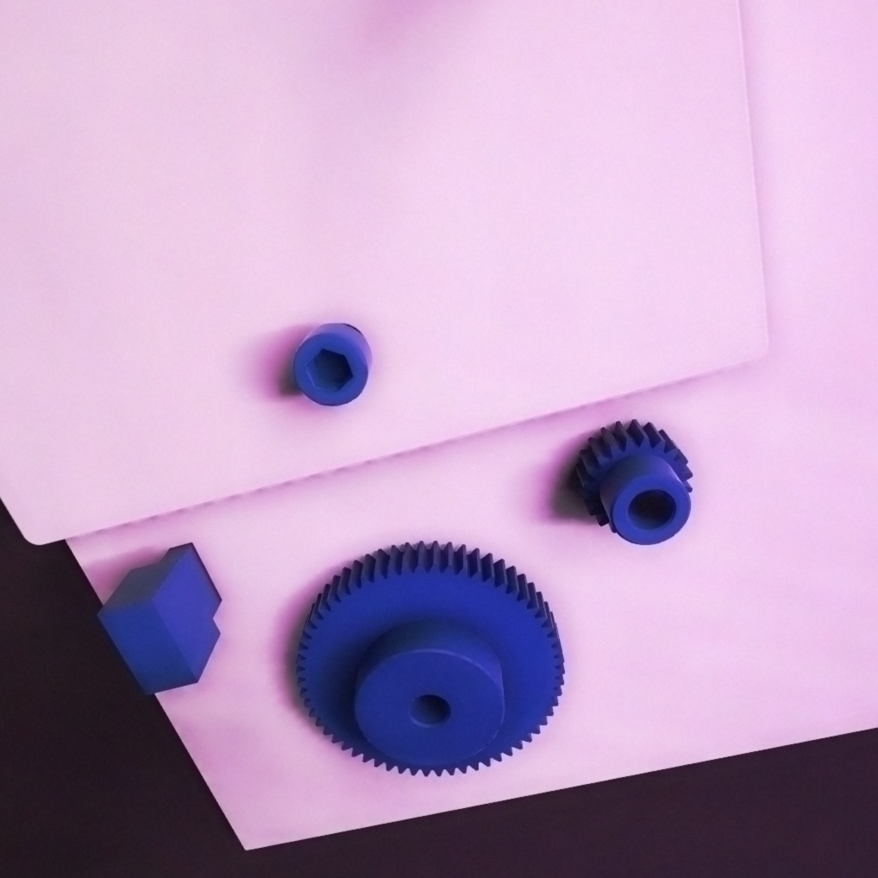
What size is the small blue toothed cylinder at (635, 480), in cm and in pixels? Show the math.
True span ≈ 2.6 cm
Opposite edges: (614, 430), (661, 542)
Apparent span = √((661 − 614)² + (542 − 430)²) = 121 px
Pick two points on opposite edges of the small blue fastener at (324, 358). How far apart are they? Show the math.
True span ≈ 1.2 cm
Opposite edges: (298, 346), (367, 380)
Apparent span = √((367 − 298)² + (380 − 346)²) = 77 px
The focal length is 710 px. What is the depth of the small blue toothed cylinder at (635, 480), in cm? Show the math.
Depth = focal length × true span ÷ apparent span = 710 × 2.6 ÷ 121 = 15.3 cm
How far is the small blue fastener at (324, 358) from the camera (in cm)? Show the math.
Depth = focal length × true span ÷ apparent span = 710 × 1.2 ÷ 77 = 11.1 cm
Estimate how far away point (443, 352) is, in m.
0.129
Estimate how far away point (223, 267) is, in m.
0.123
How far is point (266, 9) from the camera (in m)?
0.107
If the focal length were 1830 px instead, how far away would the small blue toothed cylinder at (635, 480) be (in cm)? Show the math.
Depth = focal length × true span ÷ apparent span = 1830 × 2.6 ÷ 121 = 39.3 cm
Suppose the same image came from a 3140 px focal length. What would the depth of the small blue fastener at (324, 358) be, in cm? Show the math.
Depth = focal length × true span ÷ apparent span = 3140 × 1.2 ÷ 77 = 48.9 cm
